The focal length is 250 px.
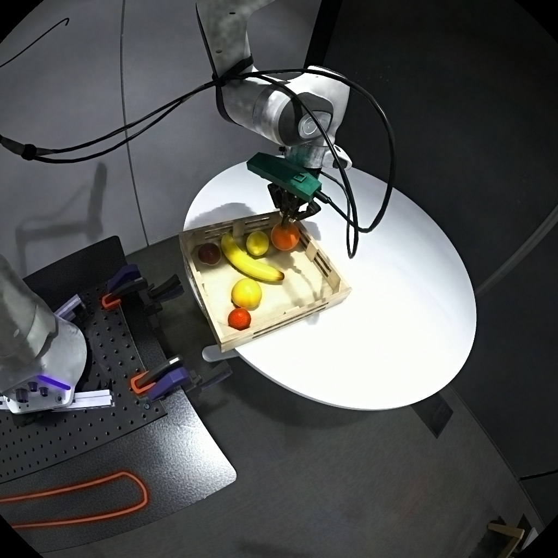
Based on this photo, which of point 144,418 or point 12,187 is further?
point 12,187

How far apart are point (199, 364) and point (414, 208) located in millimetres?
1223

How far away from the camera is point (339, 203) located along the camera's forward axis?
2.708ft

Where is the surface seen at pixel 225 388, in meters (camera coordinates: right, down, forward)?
(-0.250, 0.510, 1.081)

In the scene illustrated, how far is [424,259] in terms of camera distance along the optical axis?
750 millimetres

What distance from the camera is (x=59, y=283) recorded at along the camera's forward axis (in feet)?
1.395

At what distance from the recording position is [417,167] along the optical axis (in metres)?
1.010

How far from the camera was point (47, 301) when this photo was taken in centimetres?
39.2

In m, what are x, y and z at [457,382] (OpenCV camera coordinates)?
(1.136, 0.661, 1.225)

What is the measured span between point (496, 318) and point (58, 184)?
2202 millimetres

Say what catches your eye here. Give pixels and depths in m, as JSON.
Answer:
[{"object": "yellow banana", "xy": [261, 269], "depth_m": 0.535}, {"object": "dark red fruit", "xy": [207, 254], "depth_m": 0.518}, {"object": "yellow lemon", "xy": [261, 239], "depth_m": 0.566}, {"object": "large orange fruit", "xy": [291, 238], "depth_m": 0.584}]

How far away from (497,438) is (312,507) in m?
1.362

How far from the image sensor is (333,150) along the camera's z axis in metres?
0.250

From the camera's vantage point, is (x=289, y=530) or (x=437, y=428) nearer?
(x=289, y=530)

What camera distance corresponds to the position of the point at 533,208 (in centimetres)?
61.7

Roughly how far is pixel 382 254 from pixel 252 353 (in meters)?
0.489

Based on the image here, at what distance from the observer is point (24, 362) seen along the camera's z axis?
0.640 feet

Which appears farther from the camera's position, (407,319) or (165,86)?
(165,86)
